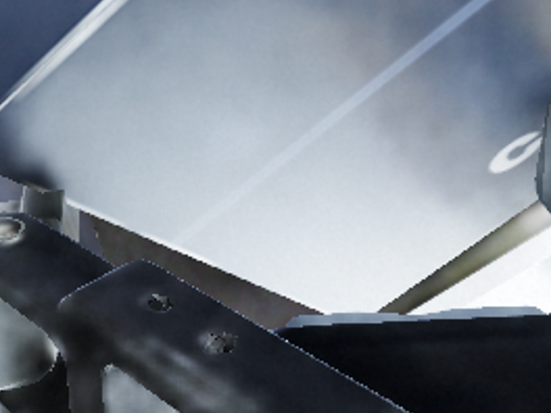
[request] Say the depth of the point at (385,57).
a) 237 millimeters
b) 135 millimeters
[reply] b
[request] Please tell me the depth of the point at (21,230) as seen from the camera.
a) 111 millimeters
b) 52 millimeters
[reply] a
[request] i need the depth for the point at (28,382)
a) 119 millimeters
b) 63 millimeters
c) 34 millimeters
[reply] a
